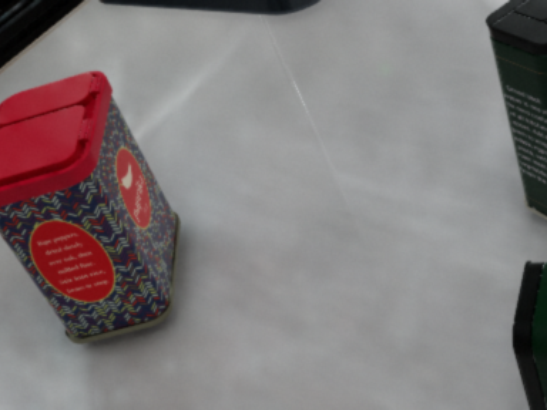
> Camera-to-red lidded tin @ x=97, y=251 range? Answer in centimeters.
It's about 36.0 cm away.
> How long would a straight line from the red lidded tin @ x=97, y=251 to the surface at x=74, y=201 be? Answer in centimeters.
They're about 2.4 cm apart.
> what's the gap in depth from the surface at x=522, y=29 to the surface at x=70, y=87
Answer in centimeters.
I'd say 7.0 cm.
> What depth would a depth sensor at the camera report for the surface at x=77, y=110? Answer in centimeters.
Close to 36.2 cm.
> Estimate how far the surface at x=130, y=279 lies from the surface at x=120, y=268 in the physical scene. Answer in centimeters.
Close to 0.7 cm.
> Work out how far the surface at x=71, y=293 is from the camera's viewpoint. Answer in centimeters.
37.3 cm or so.
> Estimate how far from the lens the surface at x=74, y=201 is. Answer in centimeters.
Roughly 34.5 cm from the viewpoint.
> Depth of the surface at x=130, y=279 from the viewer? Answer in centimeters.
I'd say 37.0 cm.
